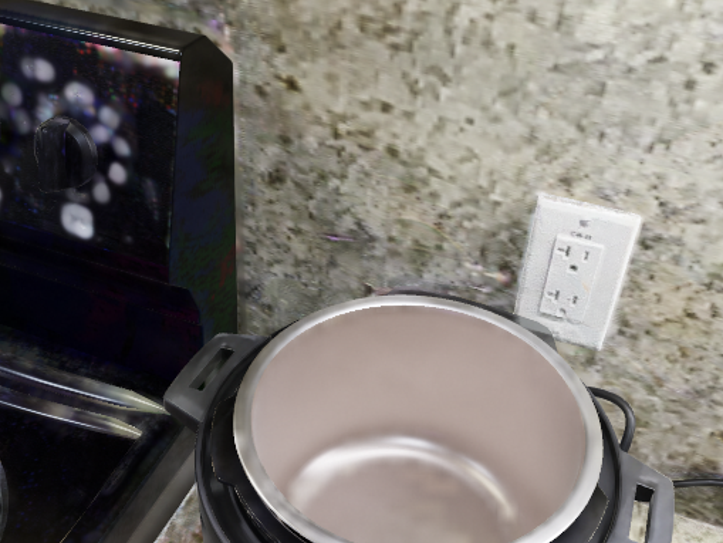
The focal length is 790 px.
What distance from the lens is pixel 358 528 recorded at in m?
0.512

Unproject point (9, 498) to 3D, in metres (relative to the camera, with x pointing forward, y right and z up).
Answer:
(0.554, -0.243, -0.156)

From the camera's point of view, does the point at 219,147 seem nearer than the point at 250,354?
No

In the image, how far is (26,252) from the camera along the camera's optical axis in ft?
1.994

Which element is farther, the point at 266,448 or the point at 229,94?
the point at 229,94

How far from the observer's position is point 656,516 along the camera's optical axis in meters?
0.405

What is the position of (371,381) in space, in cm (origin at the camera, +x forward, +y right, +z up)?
(53.7, 0.7, -7.5)

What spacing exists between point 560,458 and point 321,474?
17.0 centimetres

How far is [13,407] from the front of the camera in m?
0.617

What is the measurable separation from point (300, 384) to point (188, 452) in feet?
0.585

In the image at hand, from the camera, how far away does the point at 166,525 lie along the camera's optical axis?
60.9cm

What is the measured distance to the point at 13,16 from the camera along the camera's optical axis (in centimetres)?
50.3

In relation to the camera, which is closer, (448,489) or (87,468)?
(448,489)

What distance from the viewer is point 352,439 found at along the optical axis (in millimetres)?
561

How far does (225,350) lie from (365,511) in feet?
0.471

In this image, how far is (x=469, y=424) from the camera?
0.546 metres

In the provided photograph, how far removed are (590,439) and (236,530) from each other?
19.0cm
